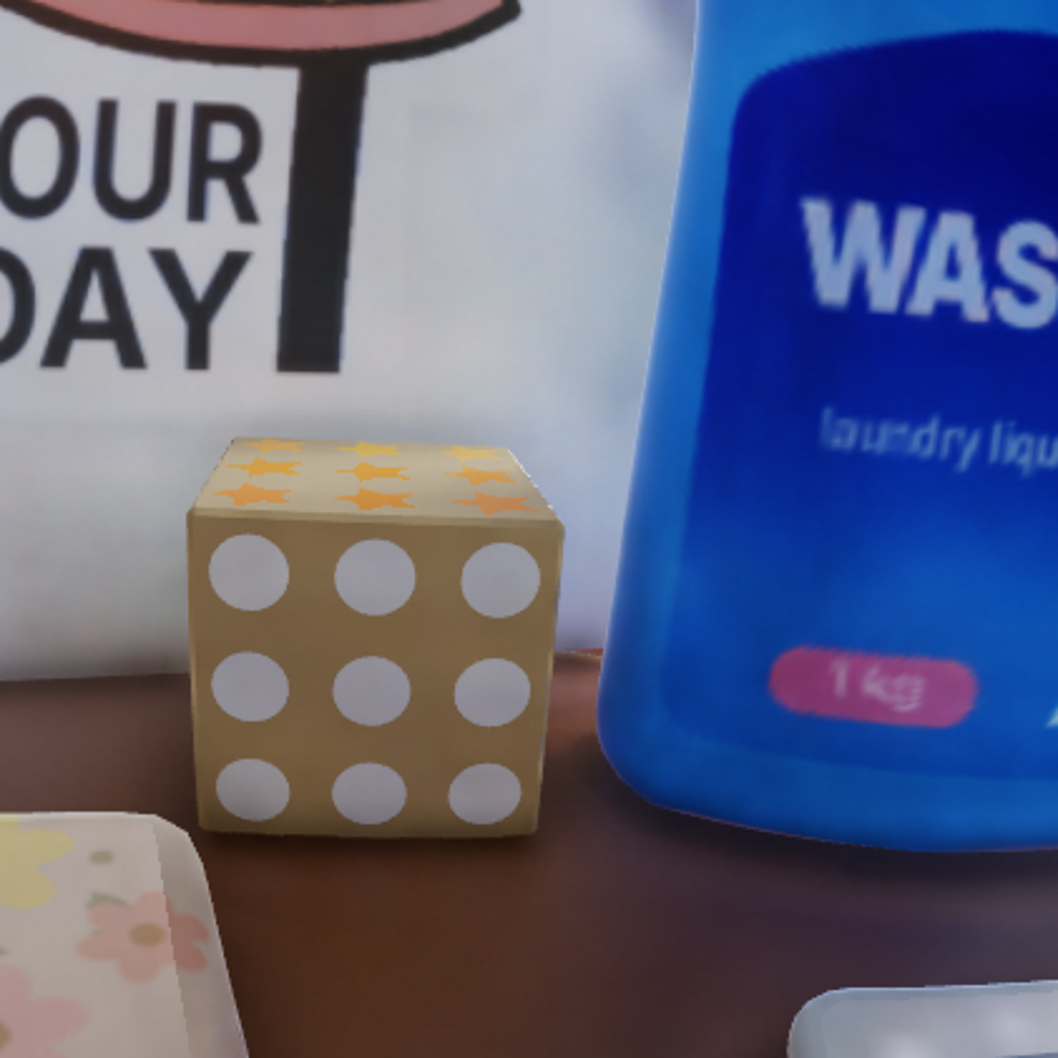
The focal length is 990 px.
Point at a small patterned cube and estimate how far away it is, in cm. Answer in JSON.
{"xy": [322, 559], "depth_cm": 14.1}
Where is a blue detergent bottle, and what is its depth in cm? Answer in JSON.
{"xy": [883, 632], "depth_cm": 13.8}
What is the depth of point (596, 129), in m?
0.21
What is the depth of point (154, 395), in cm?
18.8
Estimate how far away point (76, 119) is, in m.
0.18
